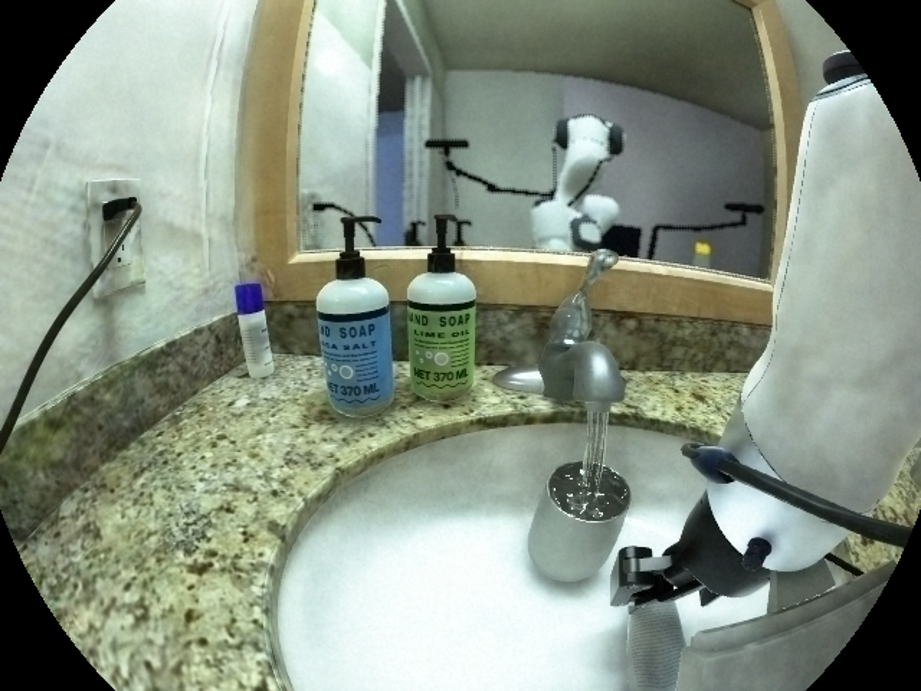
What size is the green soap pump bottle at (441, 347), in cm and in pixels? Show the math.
True span: about 12.4 cm
Edges: (441, 273), (441, 401)
Apparent span = 401 - 273 = 128 px
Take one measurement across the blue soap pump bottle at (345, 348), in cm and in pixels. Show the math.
True span: about 6.4 cm
Edges: (321, 350), (391, 345)
Apparent span = sqrt((391 - 321)^2 + (350 - 345)^2) = 70 px
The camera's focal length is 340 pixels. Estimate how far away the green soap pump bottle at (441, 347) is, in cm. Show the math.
Depth = focal length * true span / apparent span = 340 * 12.4 / 128 = 32.9 cm
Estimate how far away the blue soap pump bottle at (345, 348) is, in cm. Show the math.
Depth = focal length * true span / apparent span = 340 * 6.4 / 70 = 31.1 cm
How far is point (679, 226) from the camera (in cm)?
35.8
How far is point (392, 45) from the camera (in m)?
0.309
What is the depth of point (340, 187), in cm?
38.3
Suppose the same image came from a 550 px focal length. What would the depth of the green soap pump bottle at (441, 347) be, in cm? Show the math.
Depth = focal length * true span / apparent span = 550 * 12.4 / 128 = 53.3 cm
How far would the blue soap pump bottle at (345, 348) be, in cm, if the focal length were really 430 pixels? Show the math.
Depth = focal length * true span / apparent span = 430 * 6.4 / 70 = 39.3 cm
